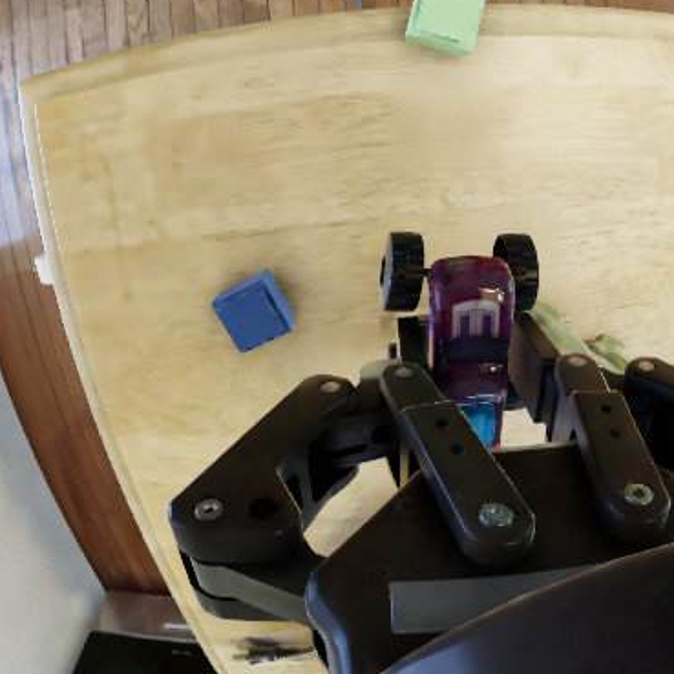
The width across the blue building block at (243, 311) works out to 4 cm.
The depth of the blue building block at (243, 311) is 26 cm.
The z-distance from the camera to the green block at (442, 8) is 21 cm.
